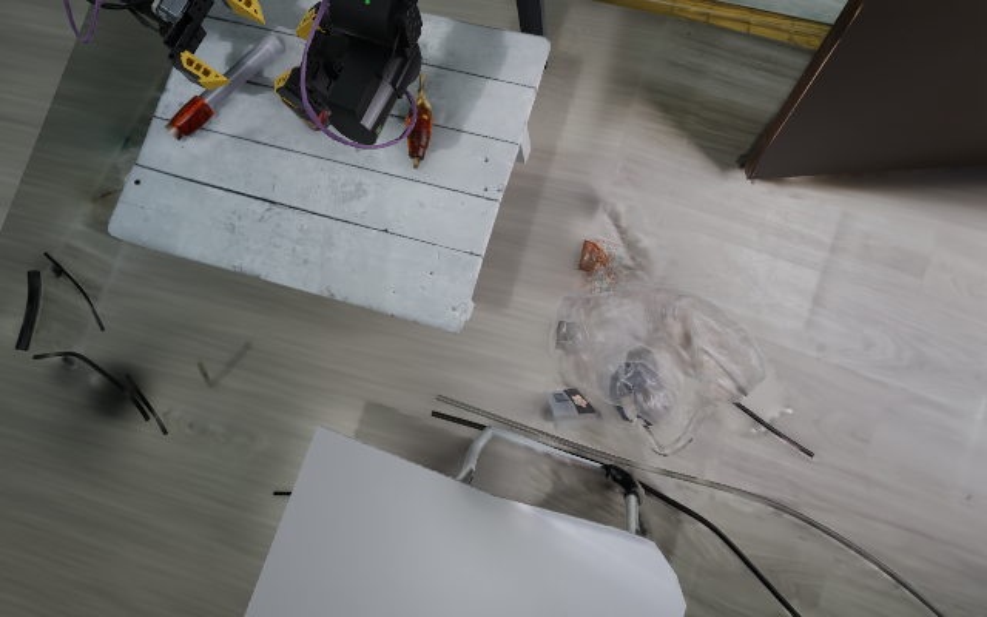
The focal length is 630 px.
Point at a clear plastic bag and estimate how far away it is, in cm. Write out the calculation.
Pixel: (660, 332)
Edges: (606, 402), (698, 295)
Apparent span = sqrt((698 - 606)^2 + (402 - 295)^2) = 141 px
Real span: about 24.7 cm
Depth = focal length * real span / apparent span = 630 * 24.7 / 141 = 110.4 cm
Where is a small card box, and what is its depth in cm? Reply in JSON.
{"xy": [574, 406], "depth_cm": 116.0}
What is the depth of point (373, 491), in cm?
97.0
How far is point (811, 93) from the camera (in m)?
0.893
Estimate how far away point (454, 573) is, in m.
0.929
